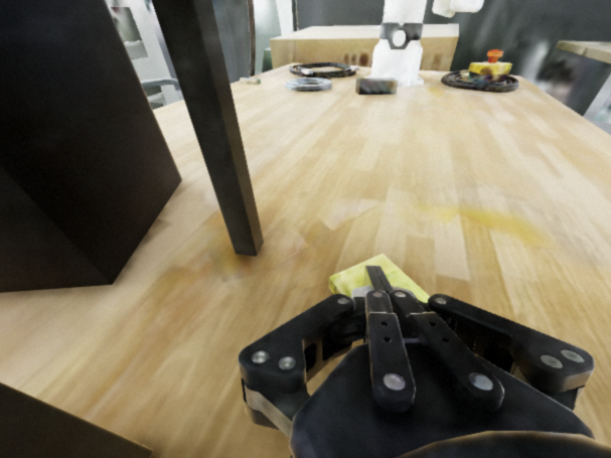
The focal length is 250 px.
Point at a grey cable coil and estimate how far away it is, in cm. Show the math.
Location: (305, 88)
Opposite edges: (283, 84), (331, 84)
Apparent span = 331 − 283 = 48 px
Physical span ≈ 13.5 cm
Depth = focal length × physical span / apparent span = 250 × 13.5 / 48 = 70.3 cm
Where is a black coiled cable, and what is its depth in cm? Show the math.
Location: (350, 72)
Opposite edges: (289, 70), (356, 70)
Apparent span = 356 − 289 = 67 px
Physical span ≈ 23.4 cm
Depth = focal length × physical span / apparent span = 250 × 23.4 / 67 = 87.3 cm
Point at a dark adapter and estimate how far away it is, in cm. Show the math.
Location: (376, 84)
Opposite edges: (355, 86), (397, 85)
Apparent span = √((397 − 355)² + (86 − 85)²) = 42 px
Physical span ≈ 11.1 cm
Depth = focal length × physical span / apparent span = 250 × 11.1 / 42 = 66.1 cm
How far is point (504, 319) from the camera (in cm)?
10.8
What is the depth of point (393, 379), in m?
0.072
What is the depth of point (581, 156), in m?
0.386
